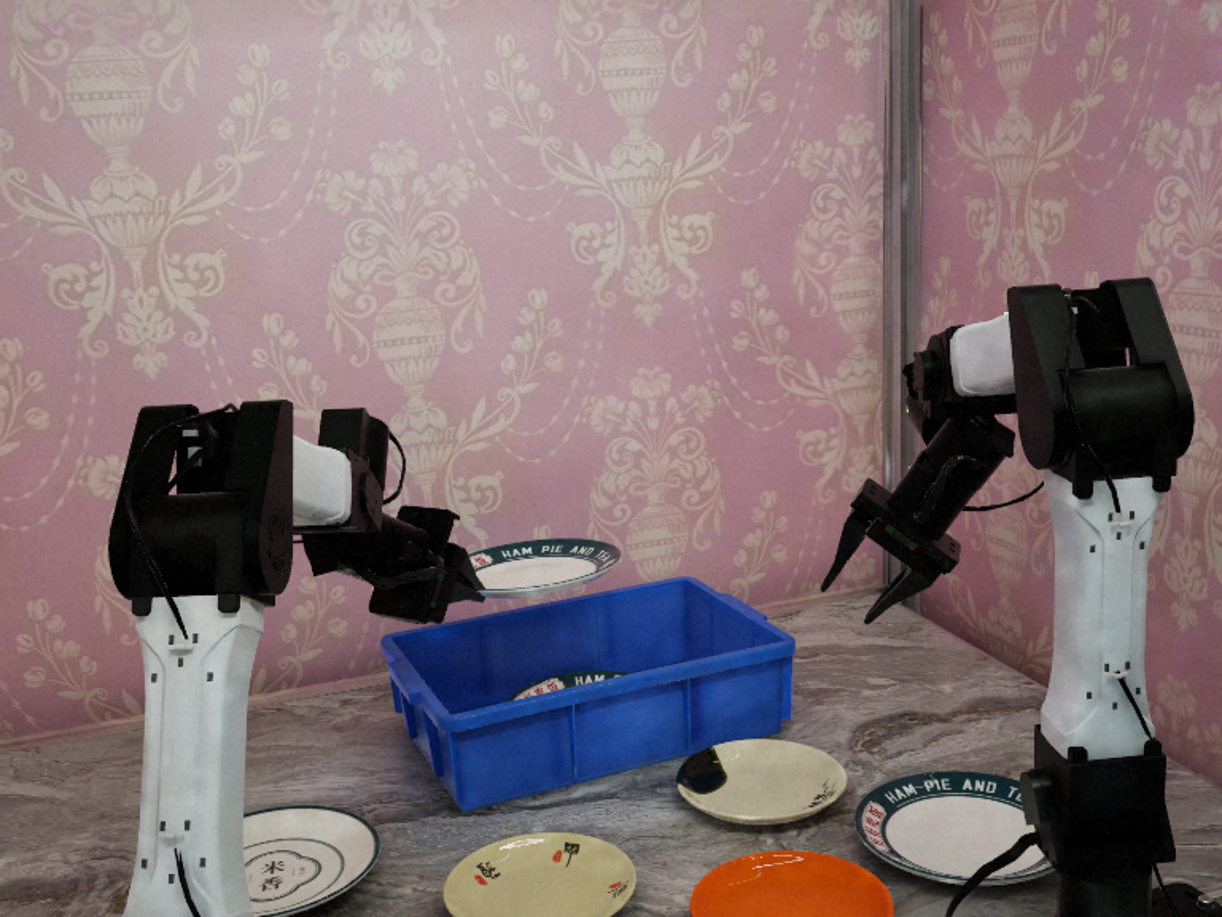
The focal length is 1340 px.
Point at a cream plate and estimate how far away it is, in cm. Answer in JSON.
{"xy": [737, 792], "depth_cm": 120.0}
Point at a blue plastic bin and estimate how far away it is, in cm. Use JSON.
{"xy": [441, 688], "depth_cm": 140.3}
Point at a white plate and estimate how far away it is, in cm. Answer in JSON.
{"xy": [530, 573], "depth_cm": 132.7}
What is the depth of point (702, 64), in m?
1.521
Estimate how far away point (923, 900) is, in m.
1.025
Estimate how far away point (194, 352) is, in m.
1.412
